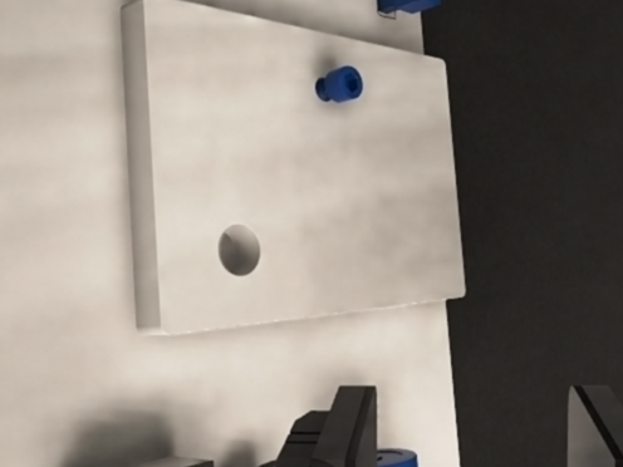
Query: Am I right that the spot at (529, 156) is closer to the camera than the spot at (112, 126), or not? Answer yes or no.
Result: no
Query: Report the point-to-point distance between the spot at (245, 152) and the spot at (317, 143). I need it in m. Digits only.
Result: 0.033
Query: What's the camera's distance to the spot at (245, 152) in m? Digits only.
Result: 0.288
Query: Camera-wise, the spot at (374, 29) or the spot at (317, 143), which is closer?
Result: spot at (317, 143)
